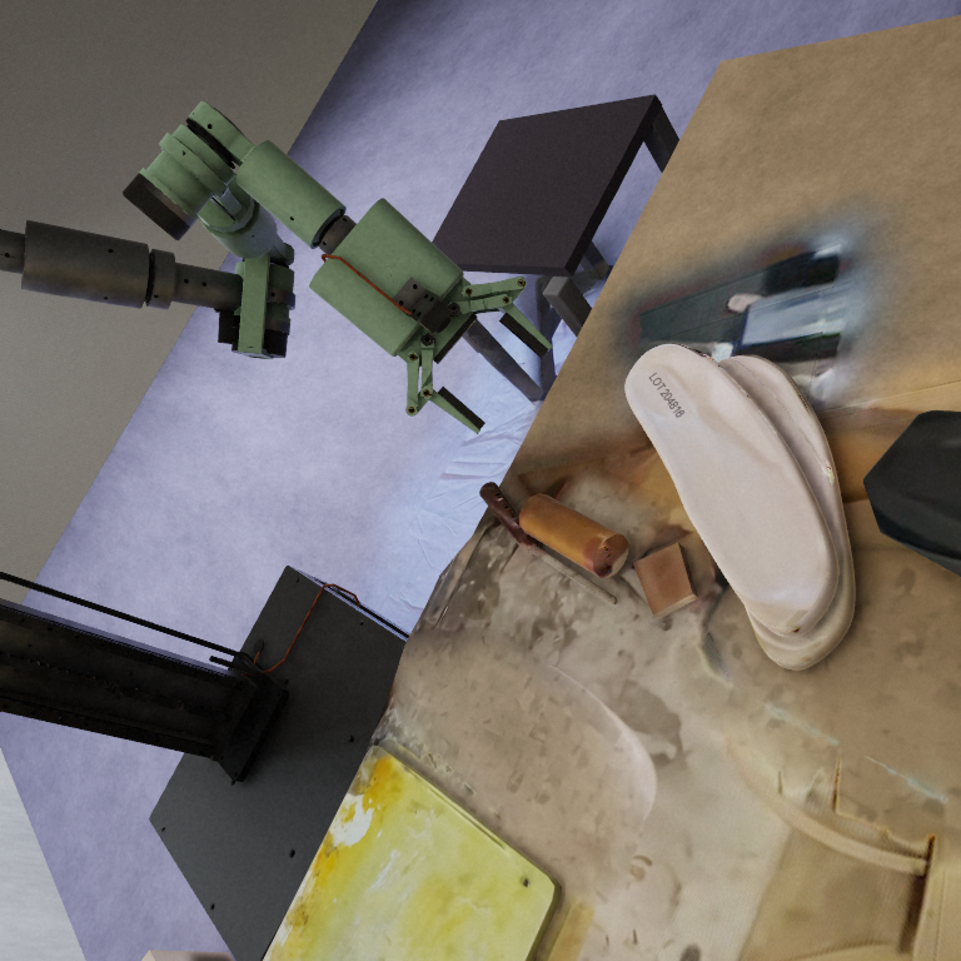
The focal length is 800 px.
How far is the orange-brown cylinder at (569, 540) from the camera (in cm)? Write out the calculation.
Actual size ≈ 4.2 cm
Opposite edges: (562, 555), (584, 514)
Size in pixels = √((584 − 562)² + (555 − 514)²) = 47 px
Distance = focal length × actual size / size in pixels = 800 × 4.2 / 47 = 71.5 cm
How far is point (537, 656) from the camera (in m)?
0.722
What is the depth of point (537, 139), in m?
1.534
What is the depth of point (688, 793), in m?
0.583
